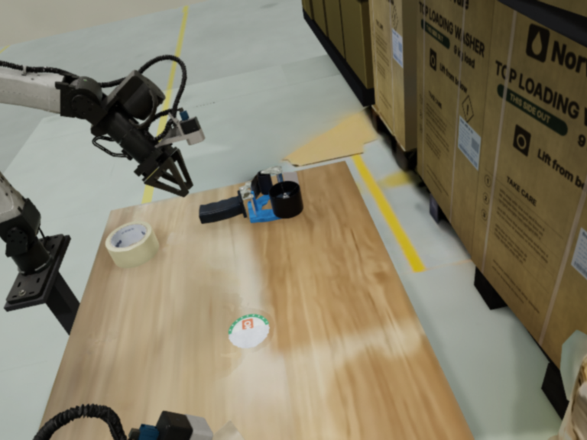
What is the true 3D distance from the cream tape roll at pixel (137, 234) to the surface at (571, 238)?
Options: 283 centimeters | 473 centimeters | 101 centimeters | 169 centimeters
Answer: 101 centimeters
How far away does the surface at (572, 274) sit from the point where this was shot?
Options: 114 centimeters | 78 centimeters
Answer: 114 centimeters
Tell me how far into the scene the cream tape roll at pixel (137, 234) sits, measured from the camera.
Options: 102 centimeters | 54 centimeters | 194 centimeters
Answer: 102 centimeters
